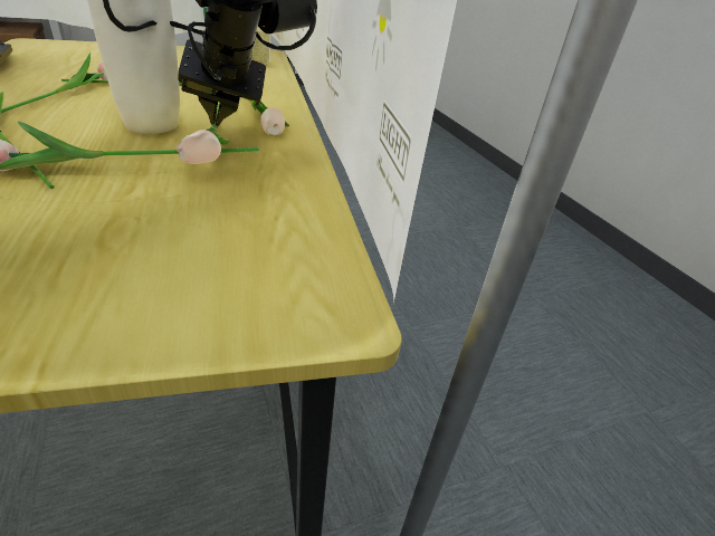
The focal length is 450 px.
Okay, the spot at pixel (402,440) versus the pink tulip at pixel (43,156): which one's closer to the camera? the pink tulip at pixel (43,156)
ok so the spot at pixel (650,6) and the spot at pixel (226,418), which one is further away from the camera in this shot the spot at pixel (650,6)
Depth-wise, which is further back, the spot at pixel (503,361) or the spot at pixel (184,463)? the spot at pixel (503,361)
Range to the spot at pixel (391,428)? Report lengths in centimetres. about 113.8 cm
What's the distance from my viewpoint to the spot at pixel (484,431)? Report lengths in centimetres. about 115.5 cm
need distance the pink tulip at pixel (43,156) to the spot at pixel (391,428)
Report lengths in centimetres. about 93.7 cm
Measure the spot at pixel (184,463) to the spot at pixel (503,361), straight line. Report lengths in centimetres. about 91.6 cm
